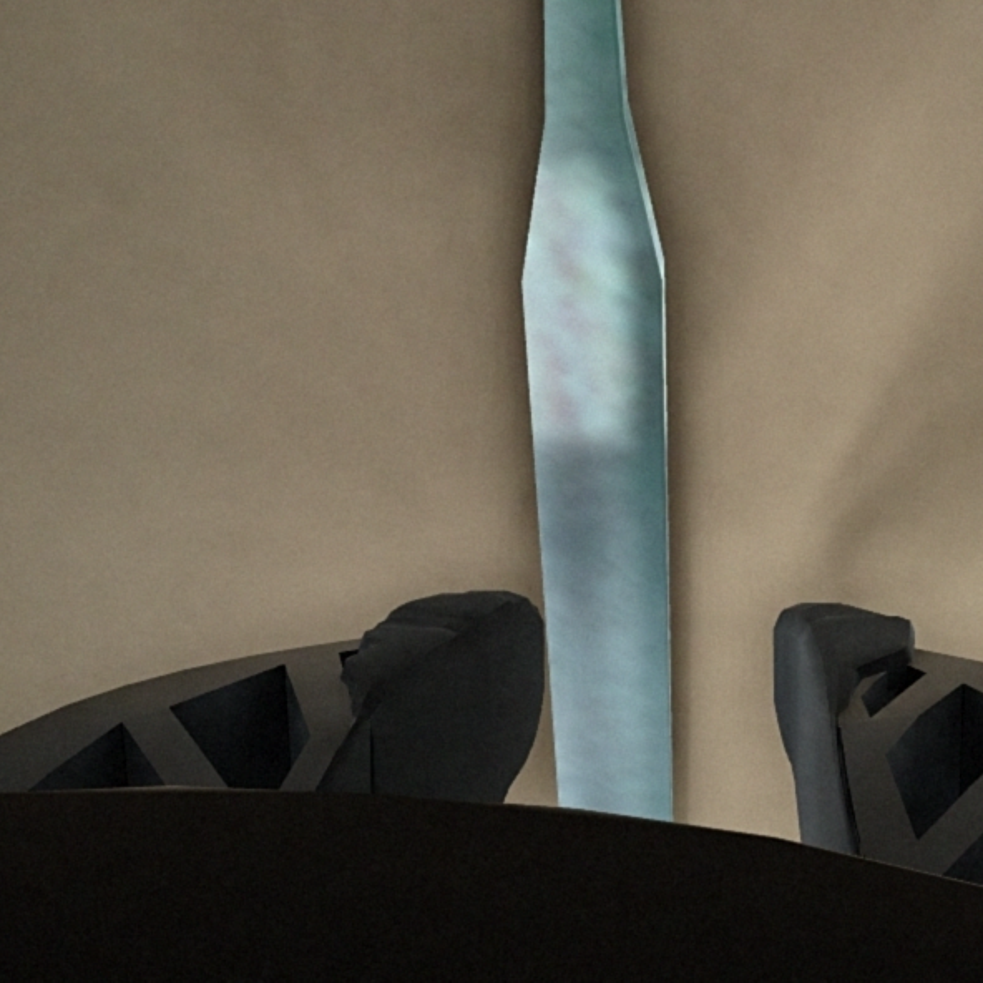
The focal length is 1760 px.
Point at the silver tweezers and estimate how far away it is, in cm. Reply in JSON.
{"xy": [585, 158], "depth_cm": 12.0}
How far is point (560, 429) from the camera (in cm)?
12.8
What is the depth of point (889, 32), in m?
0.122
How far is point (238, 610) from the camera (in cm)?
13.9
